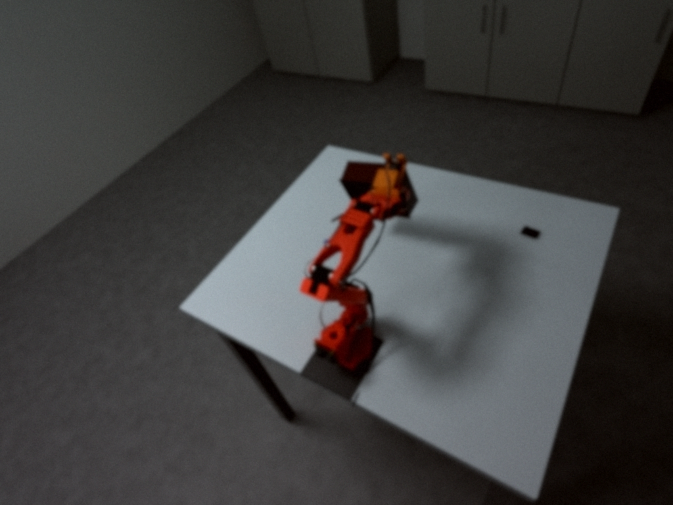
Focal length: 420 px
Q: How far back from the lens is the point at (364,400)? Give it in cm.
A: About 75 cm from the camera.
Q: Now determine: the point at (608,404) or the point at (98,360), which is farther from the camera?
A: The point at (98,360) lies farther out.
Q: Now determine: the point at (334,150) or the point at (76,303), which is farther from the camera?
A: The point at (76,303).
